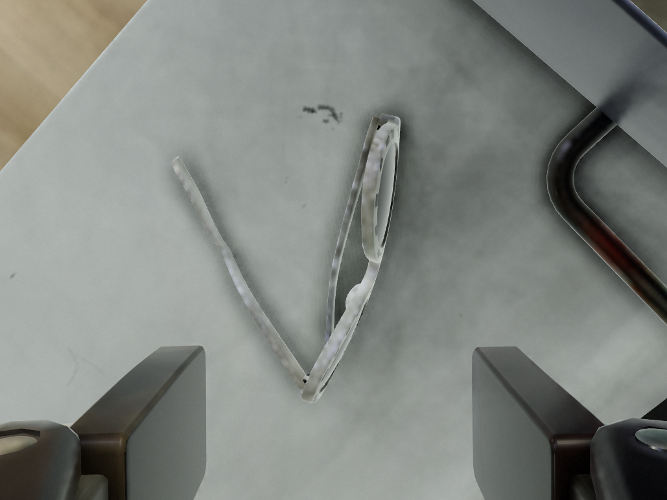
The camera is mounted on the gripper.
In the gripper's own frame, what is the left/right and up/down move toward the glasses near (382, 128)? Answer in a sentence.
Lining up the fingers on the glasses near (382, 128) means moving them 15mm right and 57mm up.
How far is the spot at (327, 128) from my fingertips? Tell me briefly.
The spot at (327, 128) sits 168mm from the gripper's fingertips.
Horizontal and vertical move so the jaws point at the spot at (183, 52)? Answer in a sentence.
The horizontal and vertical correction to target the spot at (183, 52) is 66mm left and 90mm up.
What move do the gripper fingers need, in their own frame, to reach the spot at (250, 445)? Answer in a sentence.
The fingertips will meet the spot at (250, 445) after a gripper-frame move of 46mm left, 92mm down and 193mm forward.
